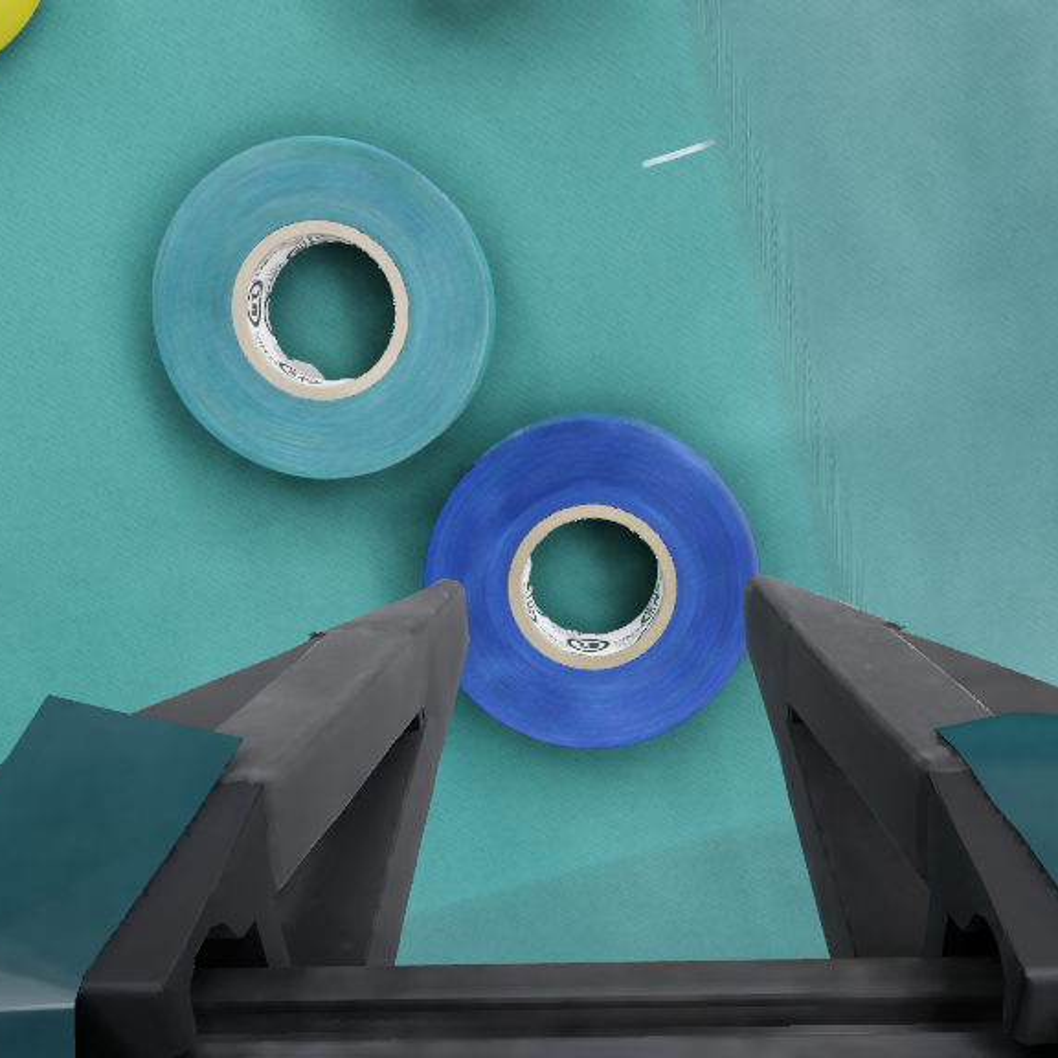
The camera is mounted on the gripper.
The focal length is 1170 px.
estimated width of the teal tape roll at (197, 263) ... 2.9 in
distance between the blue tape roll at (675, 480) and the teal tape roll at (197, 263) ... 4.4 in
